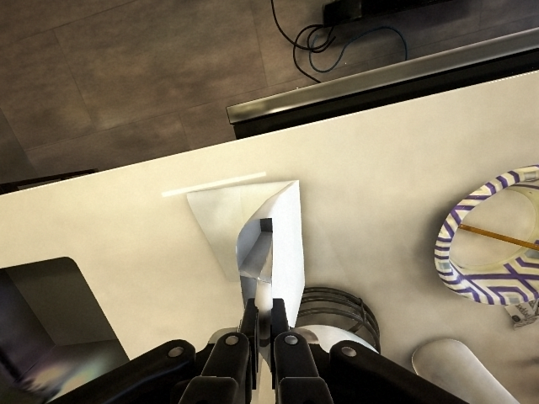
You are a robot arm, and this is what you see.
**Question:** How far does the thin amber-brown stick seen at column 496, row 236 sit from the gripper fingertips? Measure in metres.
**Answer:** 0.262 metres

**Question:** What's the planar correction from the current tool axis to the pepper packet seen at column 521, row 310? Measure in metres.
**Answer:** right: 0.320 metres; down: 0.064 metres

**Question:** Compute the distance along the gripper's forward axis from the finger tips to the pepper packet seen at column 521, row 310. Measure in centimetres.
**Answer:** 14.4 centimetres

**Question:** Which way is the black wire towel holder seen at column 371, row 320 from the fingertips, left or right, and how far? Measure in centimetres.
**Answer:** right: 13.3 centimetres

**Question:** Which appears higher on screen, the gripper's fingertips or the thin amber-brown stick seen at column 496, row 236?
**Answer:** the thin amber-brown stick seen at column 496, row 236

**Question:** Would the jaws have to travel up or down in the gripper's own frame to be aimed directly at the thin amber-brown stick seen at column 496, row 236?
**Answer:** up

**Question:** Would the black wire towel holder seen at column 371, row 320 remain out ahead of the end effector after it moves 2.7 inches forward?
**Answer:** yes

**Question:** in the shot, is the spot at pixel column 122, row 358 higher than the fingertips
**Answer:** no

